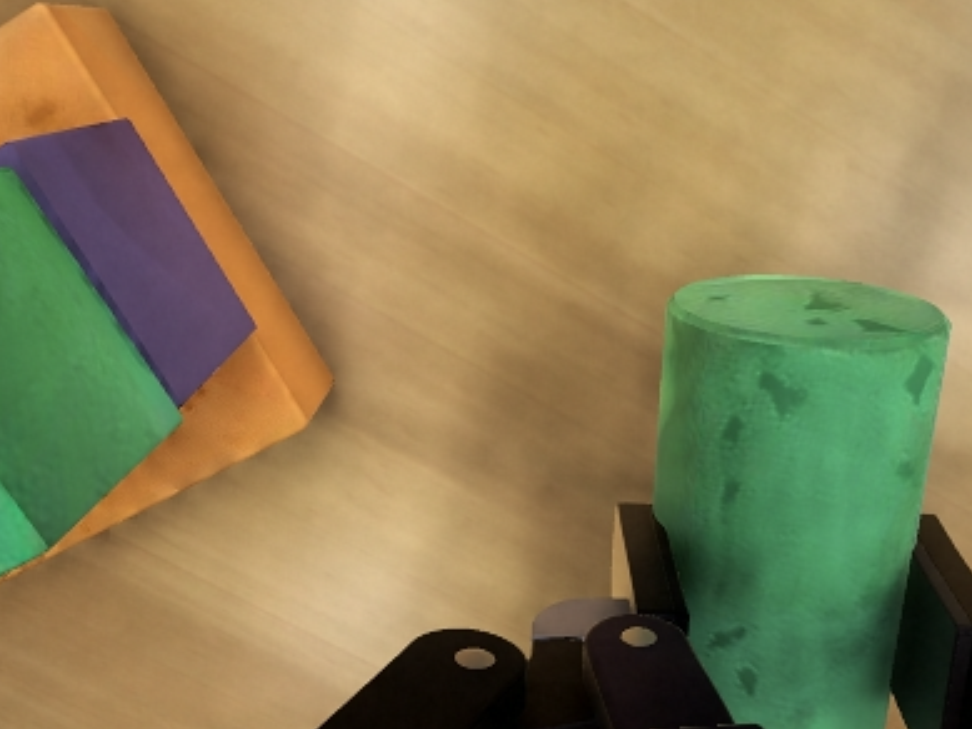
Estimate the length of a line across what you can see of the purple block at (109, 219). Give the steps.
True span ≈ 4.0 cm
Endpoints: (29, 137), (236, 349)
Apparent span = √((236 − 29)² + (349 − 137)²) = 296 px
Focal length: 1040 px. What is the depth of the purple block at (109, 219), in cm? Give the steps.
Distance = focal length × true span / apparent span = 1040 × 4.0 / 296 = 14.1 cm
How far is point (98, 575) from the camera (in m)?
0.21
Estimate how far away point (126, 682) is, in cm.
21.5
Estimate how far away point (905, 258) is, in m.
0.18
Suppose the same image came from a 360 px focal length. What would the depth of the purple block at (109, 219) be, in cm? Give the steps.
Distance = focal length × true span / apparent span = 360 × 4.0 / 296 = 4.9 cm
